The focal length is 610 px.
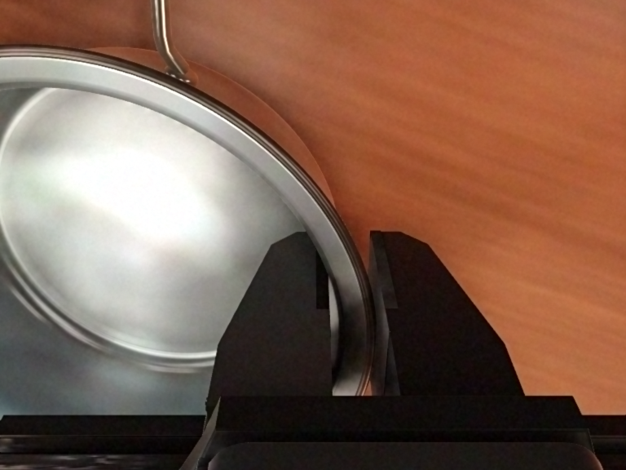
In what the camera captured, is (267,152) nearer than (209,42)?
Yes

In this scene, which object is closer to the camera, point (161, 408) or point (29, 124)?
point (29, 124)

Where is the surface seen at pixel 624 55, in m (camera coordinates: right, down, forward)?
(0.056, -0.032, 0.109)

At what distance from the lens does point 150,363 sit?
0.16m

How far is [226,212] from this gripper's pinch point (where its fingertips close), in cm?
3.1

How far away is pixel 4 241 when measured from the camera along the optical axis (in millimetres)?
142

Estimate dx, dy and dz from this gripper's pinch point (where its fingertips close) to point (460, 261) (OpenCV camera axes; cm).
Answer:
(2.6, -0.3, 1.4)

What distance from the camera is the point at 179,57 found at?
91 millimetres

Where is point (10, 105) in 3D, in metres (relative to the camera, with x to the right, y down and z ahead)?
(-0.061, -0.026, 0.123)

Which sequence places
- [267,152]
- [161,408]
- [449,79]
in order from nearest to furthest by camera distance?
[267,152], [449,79], [161,408]

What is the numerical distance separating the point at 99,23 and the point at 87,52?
0.125ft

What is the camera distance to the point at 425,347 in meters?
0.08

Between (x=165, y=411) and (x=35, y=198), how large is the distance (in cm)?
5.8

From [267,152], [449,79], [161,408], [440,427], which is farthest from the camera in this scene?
[161,408]

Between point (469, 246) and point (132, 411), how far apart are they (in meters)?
0.09

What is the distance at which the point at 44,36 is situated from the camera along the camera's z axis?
11.8cm

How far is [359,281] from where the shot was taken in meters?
0.10

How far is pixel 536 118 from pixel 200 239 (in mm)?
74

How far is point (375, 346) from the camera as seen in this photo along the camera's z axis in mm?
104

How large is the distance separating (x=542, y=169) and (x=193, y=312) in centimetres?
8.6

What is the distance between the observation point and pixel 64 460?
7.8cm

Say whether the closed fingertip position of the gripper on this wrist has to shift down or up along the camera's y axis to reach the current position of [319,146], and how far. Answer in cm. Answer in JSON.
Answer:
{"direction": "up", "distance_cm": 2.6}

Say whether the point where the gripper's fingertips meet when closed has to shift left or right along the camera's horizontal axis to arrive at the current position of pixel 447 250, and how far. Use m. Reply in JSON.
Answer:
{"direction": "right", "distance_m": 0.023}

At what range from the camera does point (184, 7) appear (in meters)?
0.11

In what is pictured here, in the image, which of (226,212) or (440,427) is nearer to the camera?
(440,427)

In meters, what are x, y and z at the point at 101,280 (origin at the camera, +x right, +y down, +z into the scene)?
(-0.051, 0.011, 0.146)

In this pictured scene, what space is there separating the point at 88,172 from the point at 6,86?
0.145ft
